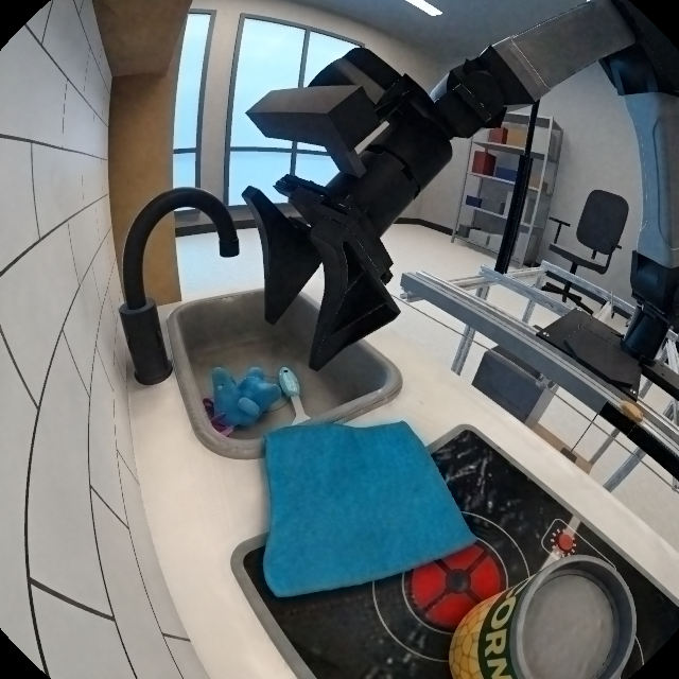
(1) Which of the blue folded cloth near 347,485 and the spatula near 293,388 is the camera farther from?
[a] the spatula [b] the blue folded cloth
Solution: [a] the spatula
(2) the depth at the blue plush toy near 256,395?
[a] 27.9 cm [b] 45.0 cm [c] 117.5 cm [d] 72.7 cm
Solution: [a] 27.9 cm
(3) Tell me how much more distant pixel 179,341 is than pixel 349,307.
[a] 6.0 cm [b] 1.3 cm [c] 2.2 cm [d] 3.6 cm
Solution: [a] 6.0 cm
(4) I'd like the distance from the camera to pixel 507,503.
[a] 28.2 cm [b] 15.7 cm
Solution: [b] 15.7 cm
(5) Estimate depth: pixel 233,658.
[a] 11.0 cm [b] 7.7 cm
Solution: [b] 7.7 cm
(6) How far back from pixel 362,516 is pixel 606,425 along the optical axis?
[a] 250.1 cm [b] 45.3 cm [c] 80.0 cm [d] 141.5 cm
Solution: [c] 80.0 cm
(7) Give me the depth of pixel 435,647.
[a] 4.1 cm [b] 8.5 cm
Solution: [b] 8.5 cm
